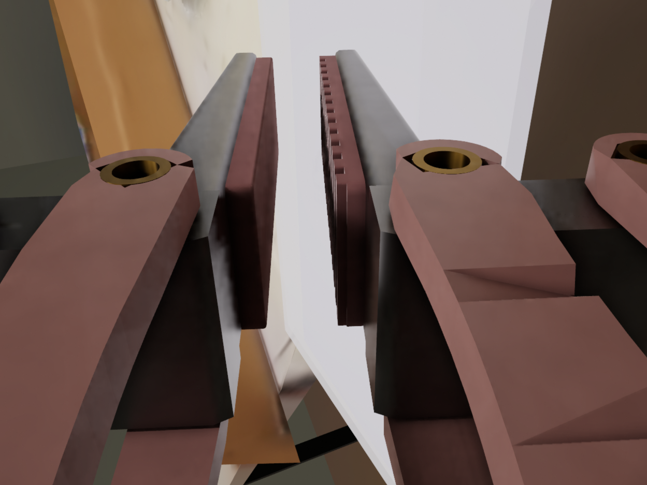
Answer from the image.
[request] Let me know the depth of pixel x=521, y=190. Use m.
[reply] 0.045 meters
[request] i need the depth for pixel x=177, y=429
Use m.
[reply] 0.060 meters
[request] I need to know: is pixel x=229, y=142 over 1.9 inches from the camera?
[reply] yes
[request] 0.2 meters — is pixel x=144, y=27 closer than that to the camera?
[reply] no
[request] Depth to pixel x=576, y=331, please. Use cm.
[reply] 3.1 centimeters
